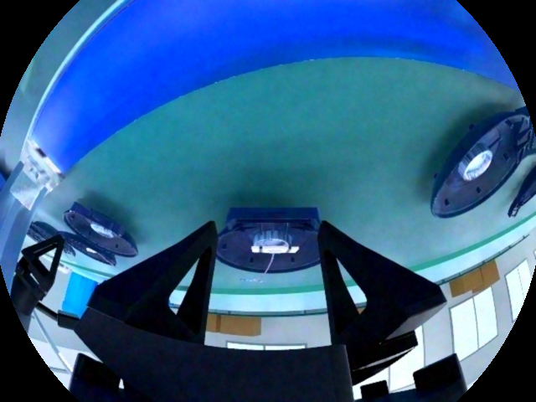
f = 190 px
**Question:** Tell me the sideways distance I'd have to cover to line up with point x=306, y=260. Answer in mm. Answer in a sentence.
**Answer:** Centering the tool tip on point x=306, y=260 calls for a sideways translation of 39 millimeters to the right.

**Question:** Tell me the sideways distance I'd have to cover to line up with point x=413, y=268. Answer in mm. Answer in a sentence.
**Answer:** Centering the tool tip on point x=413, y=268 calls for a sideways translation of 329 millimeters to the right.

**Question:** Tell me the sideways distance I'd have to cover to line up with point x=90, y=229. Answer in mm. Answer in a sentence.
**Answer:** Centering the tool tip on point x=90, y=229 calls for a sideways translation of 230 millimeters to the left.

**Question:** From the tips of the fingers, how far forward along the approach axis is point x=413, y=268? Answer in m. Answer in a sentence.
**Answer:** The forward offset of point x=413, y=268 from the gripper's fingertips along the gripper's pointing direction is 0.103 meters.

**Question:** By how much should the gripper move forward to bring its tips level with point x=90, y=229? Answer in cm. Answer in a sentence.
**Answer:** The forward offset of point x=90, y=229 from the gripper's fingertips along the gripper's pointing direction is 3.8 centimeters.

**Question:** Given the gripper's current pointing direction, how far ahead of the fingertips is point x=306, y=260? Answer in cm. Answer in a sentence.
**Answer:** Counting only the direction the gripper points, point x=306, y=260 is ahead of the jaw tips by 4.0 centimeters.

